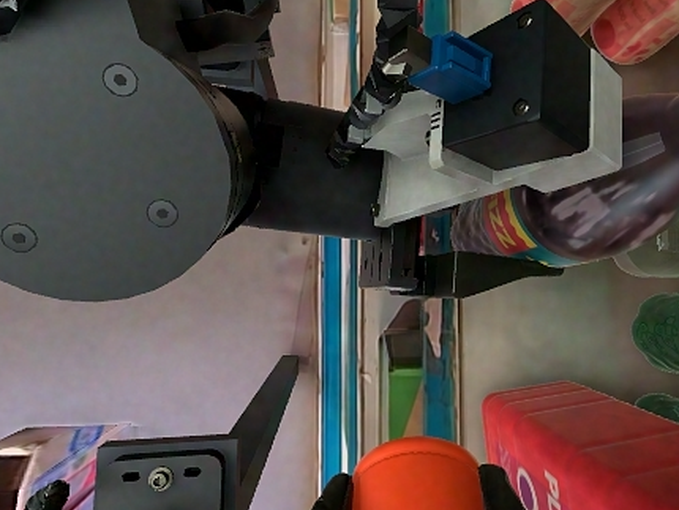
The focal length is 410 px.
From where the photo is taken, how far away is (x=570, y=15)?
27.4 centimetres

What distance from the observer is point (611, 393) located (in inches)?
12.24

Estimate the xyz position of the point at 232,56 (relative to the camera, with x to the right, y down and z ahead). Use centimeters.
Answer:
(-4.0, -8.4, 18.0)

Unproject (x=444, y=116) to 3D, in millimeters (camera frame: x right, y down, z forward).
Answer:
(30, -37, 105)

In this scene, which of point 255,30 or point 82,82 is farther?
point 255,30

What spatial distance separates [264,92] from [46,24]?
1.489 ft

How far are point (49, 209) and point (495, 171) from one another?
4.28 inches

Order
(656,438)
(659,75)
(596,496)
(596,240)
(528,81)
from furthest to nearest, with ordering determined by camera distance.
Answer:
1. (659,75)
2. (656,438)
3. (596,496)
4. (596,240)
5. (528,81)

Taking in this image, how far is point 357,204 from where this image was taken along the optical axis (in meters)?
0.169

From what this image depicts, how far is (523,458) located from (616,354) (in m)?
0.152

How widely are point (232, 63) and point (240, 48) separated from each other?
5.91 inches

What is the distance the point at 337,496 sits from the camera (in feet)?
0.270

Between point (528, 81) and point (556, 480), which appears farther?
point (556, 480)

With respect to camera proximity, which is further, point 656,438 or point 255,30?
point 656,438

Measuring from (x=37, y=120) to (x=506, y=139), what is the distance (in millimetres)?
97

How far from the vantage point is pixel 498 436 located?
273 millimetres

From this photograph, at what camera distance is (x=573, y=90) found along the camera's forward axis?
8.9 cm

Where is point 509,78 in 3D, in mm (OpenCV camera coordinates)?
(41, -41, 89)

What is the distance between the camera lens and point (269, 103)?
16.9cm

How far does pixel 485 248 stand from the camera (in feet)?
0.756

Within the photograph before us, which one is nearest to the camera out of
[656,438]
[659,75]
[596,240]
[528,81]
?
[528,81]

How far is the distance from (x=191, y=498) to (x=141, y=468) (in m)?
0.036

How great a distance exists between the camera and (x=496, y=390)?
311 millimetres
